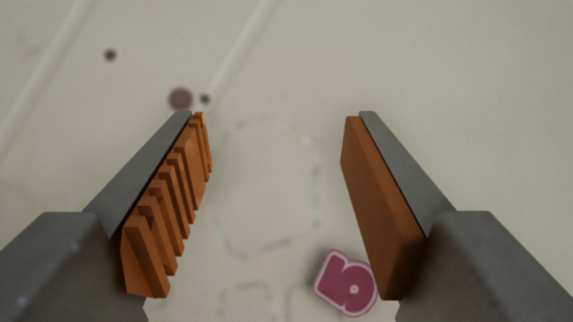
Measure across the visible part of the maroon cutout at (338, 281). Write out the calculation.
Physical size ~ 2.4 cm
Edges: (318, 272), (376, 298)
Size in pixels = sqrt((376 - 318)**2 + (298 - 272)**2) = 64 px
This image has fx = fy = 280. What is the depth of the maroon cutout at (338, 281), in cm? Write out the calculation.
Depth = focal length * physical size / size in pixels = 280 * 2.4 / 64 = 10.5 cm
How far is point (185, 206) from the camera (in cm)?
5.6
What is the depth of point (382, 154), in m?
0.052
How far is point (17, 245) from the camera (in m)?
0.028
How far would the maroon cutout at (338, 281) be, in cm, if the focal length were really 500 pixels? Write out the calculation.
Depth = focal length * physical size / size in pixels = 500 * 2.4 / 64 = 18.8 cm
